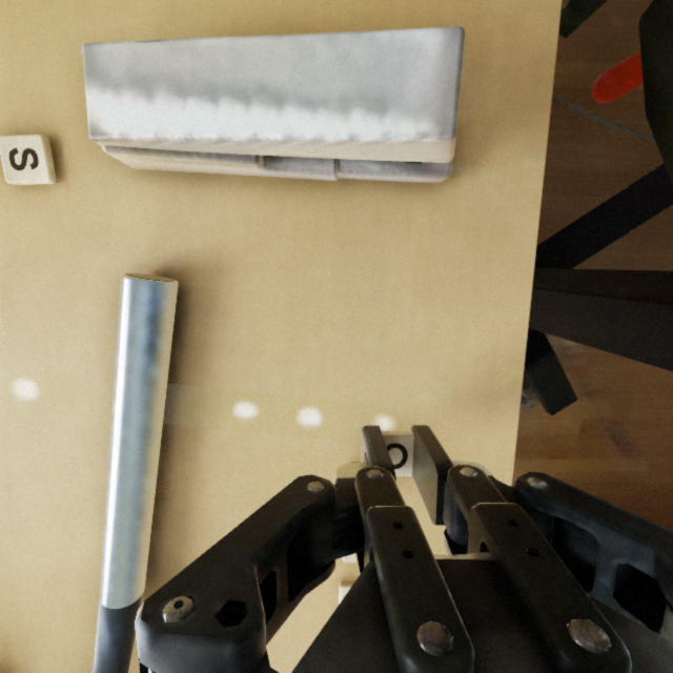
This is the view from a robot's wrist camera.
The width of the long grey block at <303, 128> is 1.9 in.
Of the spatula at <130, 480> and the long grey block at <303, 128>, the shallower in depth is the long grey block.
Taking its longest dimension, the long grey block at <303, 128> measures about 4.8 in.
